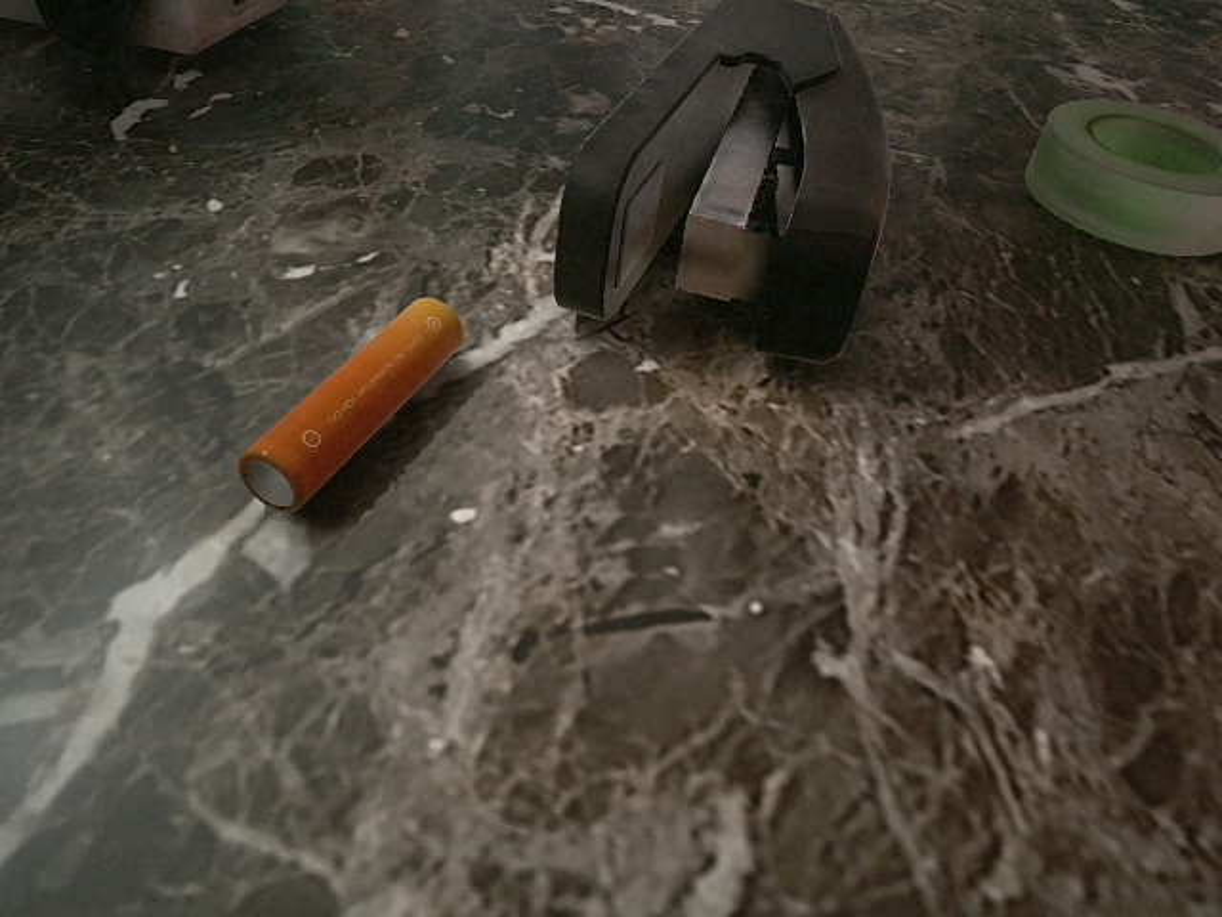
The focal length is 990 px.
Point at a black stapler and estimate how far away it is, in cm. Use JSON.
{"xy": [818, 182], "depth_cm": 15.6}
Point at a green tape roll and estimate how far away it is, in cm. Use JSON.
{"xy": [1135, 174], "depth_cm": 20.8}
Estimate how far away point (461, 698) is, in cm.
11.5
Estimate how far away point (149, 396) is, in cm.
14.8
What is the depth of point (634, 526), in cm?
13.9
